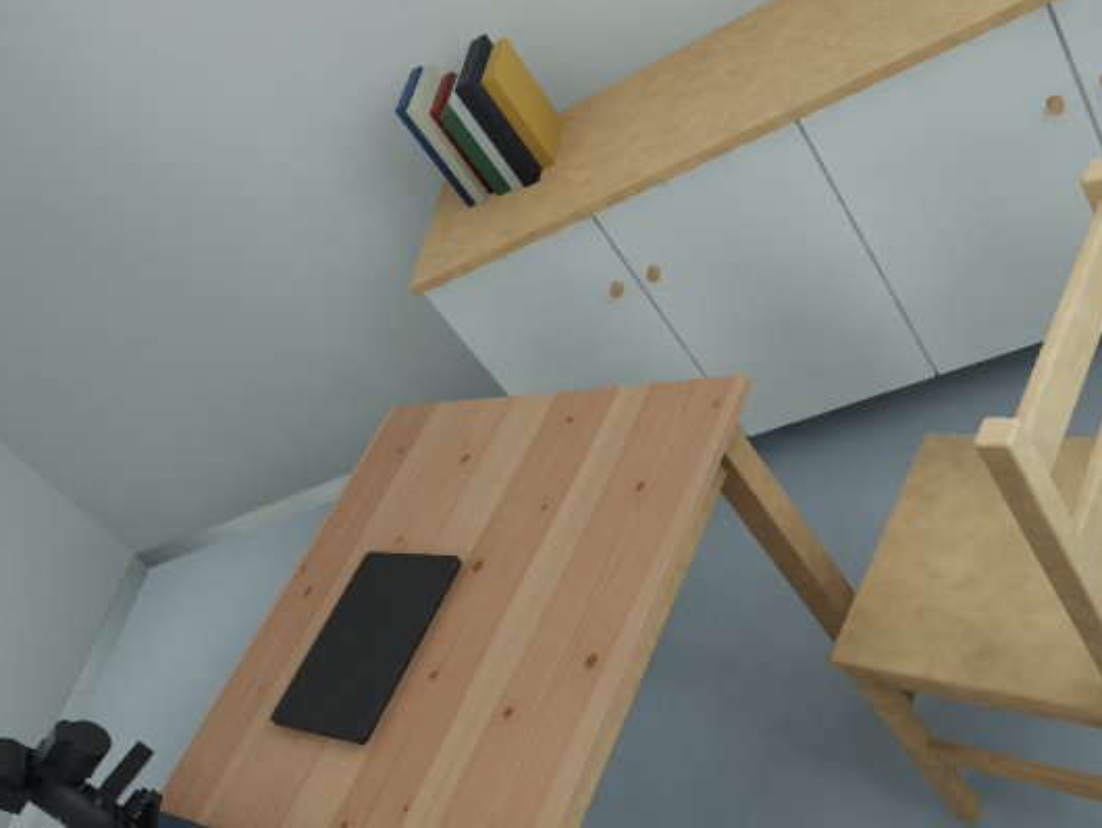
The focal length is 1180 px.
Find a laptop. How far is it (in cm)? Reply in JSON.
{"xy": [344, 679], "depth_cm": 168.5}
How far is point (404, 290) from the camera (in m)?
2.962
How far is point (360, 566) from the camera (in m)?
1.854
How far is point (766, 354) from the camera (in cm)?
234.0
